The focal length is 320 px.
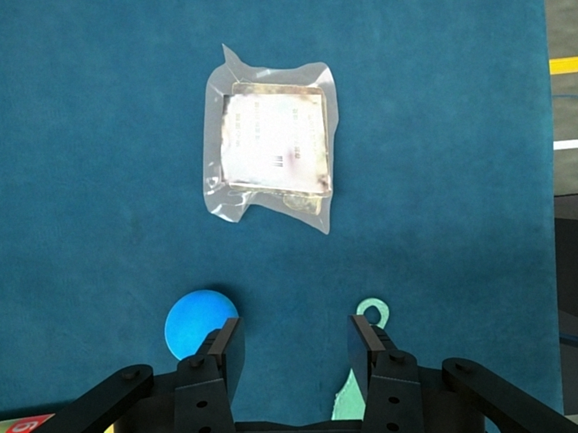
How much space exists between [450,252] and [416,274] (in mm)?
40

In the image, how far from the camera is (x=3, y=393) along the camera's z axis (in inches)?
12.71

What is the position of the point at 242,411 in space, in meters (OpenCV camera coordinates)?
(-0.047, 0.199, 0.323)

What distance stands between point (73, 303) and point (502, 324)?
0.427 m

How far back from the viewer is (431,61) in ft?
0.980

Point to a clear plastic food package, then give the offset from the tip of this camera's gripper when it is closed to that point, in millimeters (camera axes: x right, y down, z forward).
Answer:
[270, 162], offset (-18, -101, 123)

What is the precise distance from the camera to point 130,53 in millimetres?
299

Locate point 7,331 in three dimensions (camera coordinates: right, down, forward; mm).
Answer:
(-282, 115, 318)

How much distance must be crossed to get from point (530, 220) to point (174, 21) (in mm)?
390

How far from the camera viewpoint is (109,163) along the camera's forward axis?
30.6 cm

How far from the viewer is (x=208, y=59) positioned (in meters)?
0.299

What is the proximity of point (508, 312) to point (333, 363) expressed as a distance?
7.13 inches

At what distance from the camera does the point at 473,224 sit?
0.309m

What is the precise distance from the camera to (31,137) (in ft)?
0.999

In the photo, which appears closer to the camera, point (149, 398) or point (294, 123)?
point (149, 398)

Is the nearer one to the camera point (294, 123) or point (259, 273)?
point (294, 123)

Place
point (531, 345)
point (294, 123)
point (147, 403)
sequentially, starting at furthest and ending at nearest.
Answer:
point (531, 345), point (294, 123), point (147, 403)

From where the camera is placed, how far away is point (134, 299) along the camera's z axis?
0.315m
